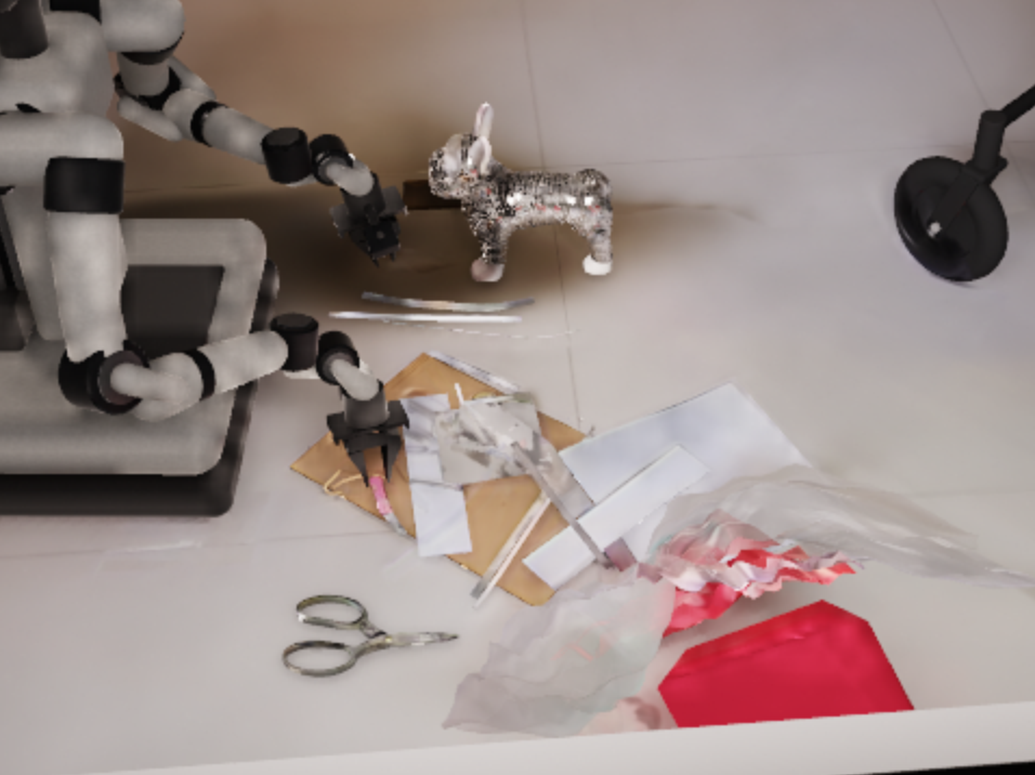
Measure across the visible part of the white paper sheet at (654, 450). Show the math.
True size ~ 30.8 cm
Edges: (569, 471), (772, 422)
Apparent size = sqrt((772 - 569)**2 + (471 - 422)**2) = 209 px
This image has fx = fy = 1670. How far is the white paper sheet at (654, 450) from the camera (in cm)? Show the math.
Distance = focal length * true size / apparent size = 1670 * 30.8 / 209 = 246.1 cm
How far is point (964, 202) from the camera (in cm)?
249.9
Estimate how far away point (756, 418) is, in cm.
239.5
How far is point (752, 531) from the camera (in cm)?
211.1
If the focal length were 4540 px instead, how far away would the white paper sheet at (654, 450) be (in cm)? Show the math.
Distance = focal length * true size / apparent size = 4540 * 30.8 / 209 = 669.1 cm
